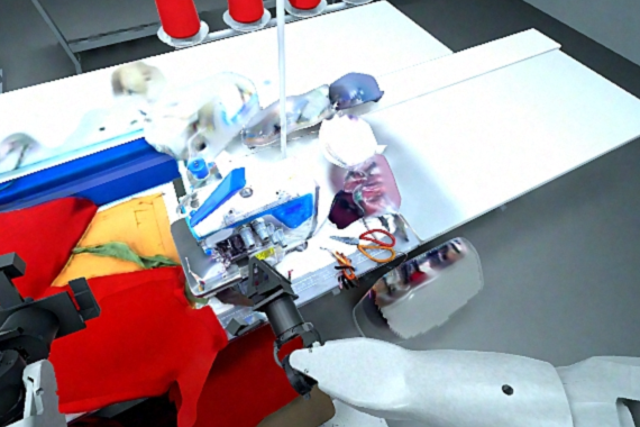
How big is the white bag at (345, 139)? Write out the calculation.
Real span ~ 16.8 cm
Endpoints: (326, 118), (364, 160)
Apparent span = sqrt((364 - 326)**2 + (160 - 118)**2) = 57 px
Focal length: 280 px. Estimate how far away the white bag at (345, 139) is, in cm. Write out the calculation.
Distance from the camera = focal length * real span / apparent span = 280 * 16.8 / 57 = 82.5 cm
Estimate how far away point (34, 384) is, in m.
0.275
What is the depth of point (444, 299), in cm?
102.9
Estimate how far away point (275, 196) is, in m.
0.582
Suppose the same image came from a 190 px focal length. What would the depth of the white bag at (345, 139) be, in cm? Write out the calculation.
Distance from the camera = focal length * real span / apparent span = 190 * 16.8 / 57 = 56.0 cm
